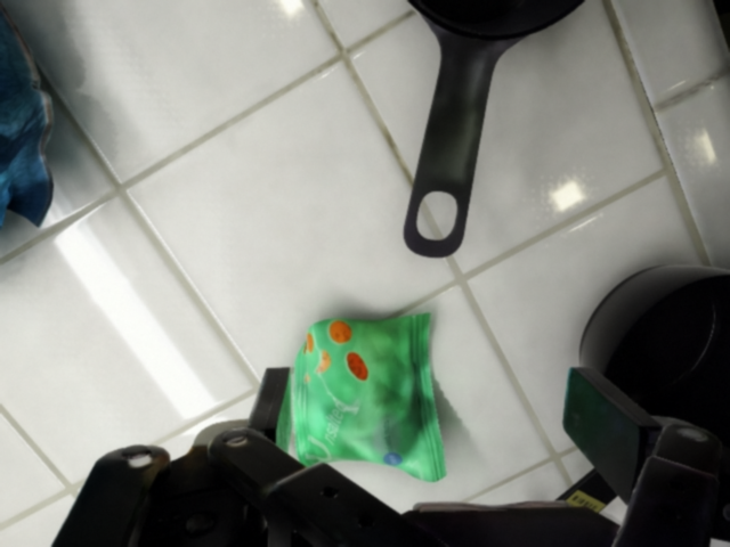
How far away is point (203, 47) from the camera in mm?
209

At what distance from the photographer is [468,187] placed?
0.619 feet

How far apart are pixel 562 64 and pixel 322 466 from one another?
0.643 ft

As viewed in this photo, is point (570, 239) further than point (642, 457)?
Yes

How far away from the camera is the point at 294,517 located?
85 millimetres

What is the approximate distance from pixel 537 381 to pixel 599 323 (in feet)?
0.147

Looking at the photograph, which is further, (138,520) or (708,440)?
(708,440)

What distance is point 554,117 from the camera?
222 mm

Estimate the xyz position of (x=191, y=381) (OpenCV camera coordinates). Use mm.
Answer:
(-84, 52, 249)

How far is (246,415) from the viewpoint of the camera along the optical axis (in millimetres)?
255

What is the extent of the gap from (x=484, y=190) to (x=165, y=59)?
0.144 m

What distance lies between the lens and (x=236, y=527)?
0.349 ft

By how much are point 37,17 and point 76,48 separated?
0.058ft

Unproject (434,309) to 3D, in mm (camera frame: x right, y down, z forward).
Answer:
(33, 17, 244)

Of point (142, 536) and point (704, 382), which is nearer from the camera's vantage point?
point (142, 536)

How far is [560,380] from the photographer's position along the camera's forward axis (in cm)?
25.7

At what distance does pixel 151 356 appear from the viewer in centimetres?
24.5
